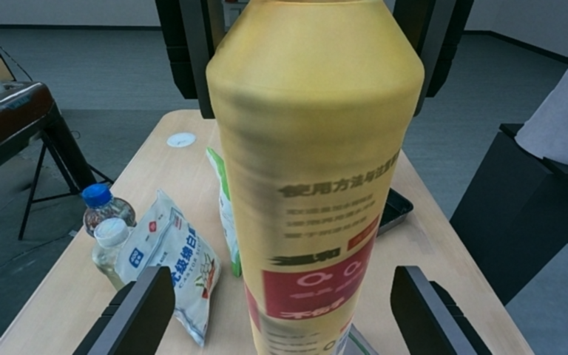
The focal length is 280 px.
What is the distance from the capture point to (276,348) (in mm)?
137

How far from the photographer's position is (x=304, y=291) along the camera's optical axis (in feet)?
0.33

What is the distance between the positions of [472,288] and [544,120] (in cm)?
31.2

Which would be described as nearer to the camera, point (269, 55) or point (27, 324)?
point (269, 55)

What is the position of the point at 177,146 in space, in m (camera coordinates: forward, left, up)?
(0.739, 0.280, 0.081)

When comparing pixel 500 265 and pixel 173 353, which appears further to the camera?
pixel 500 265

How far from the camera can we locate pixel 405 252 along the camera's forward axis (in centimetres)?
48.2

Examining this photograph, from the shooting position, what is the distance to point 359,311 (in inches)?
15.73

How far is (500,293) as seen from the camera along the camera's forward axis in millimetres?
678

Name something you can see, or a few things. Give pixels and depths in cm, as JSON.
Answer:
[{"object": "yellow bottle", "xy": [289, 156], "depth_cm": 6.7}, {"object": "white round disc", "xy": [191, 138], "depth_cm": 77.1}]

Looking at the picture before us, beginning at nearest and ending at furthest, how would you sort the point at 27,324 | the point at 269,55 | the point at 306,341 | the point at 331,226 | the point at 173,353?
the point at 269,55, the point at 331,226, the point at 306,341, the point at 173,353, the point at 27,324

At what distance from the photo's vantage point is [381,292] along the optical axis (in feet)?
1.39

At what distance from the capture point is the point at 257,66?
0.06 meters

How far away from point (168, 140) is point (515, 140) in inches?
31.14

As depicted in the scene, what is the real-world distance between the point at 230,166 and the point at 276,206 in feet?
0.06

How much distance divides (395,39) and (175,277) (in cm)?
32.7

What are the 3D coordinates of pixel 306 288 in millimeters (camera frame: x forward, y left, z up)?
(100, -8, -40)

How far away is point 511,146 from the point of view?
1.744ft
